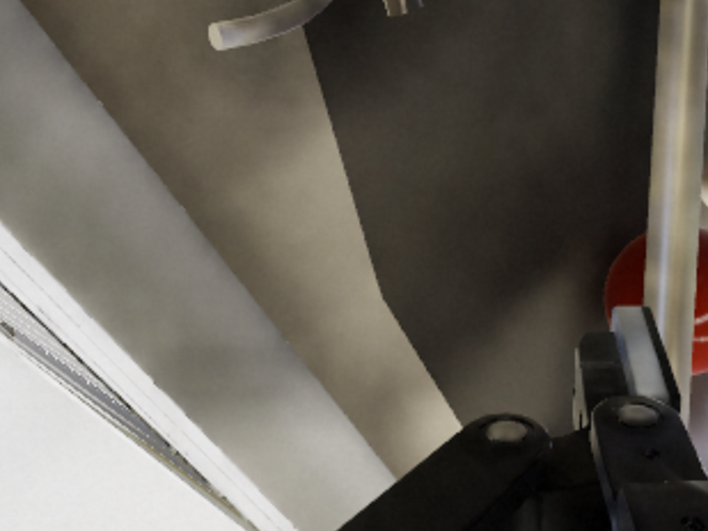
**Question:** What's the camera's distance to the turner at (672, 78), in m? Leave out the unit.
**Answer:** 0.19

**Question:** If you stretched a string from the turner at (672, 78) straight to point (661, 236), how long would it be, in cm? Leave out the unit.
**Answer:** 3

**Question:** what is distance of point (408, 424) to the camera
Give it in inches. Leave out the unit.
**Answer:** 8

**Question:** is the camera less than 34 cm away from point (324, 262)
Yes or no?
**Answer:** Yes

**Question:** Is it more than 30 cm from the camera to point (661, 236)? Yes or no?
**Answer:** No

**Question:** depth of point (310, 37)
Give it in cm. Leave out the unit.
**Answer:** 16

